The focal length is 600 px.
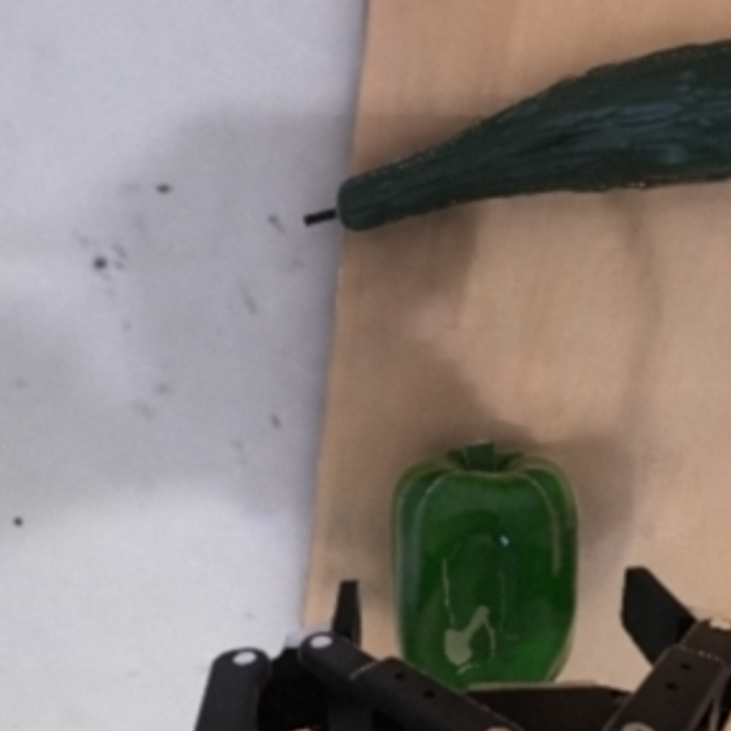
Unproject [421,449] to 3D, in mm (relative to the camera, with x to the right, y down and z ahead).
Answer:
(23, 37, 232)

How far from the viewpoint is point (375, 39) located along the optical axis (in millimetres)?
224

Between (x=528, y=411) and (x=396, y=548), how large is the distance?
76 millimetres

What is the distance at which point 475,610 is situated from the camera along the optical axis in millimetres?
173

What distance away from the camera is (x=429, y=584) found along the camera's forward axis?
0.583ft

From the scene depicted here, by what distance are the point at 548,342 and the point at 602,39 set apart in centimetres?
9.1

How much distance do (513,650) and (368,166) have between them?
166 mm

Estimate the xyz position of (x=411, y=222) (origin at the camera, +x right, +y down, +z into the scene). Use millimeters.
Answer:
(17, -42, 227)

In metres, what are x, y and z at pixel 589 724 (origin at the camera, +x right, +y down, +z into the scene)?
(0.046, 0.072, 0.104)

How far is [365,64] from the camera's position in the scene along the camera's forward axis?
0.23 meters

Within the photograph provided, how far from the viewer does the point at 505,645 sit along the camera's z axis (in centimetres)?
17.0

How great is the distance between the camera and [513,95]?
22.3 centimetres

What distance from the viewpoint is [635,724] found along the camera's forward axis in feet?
0.31

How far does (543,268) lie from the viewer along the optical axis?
0.741ft

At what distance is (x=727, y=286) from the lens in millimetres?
224
